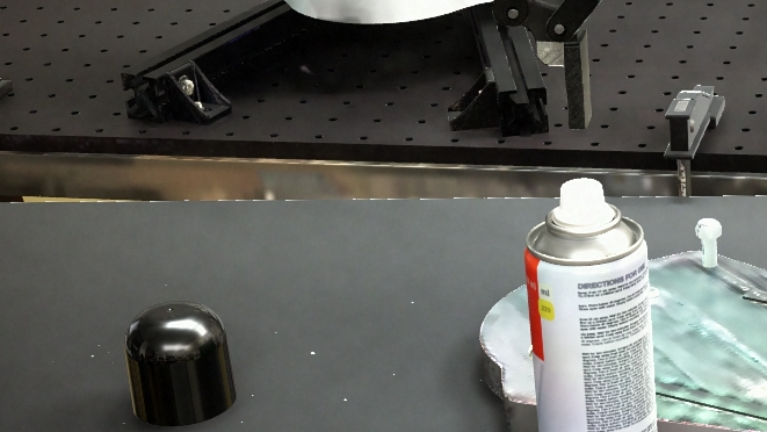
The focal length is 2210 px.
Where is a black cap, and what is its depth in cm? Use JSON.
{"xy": [190, 353], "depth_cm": 109.8}
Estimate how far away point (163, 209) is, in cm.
136.7
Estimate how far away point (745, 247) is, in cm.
126.2
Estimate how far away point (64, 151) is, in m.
1.440
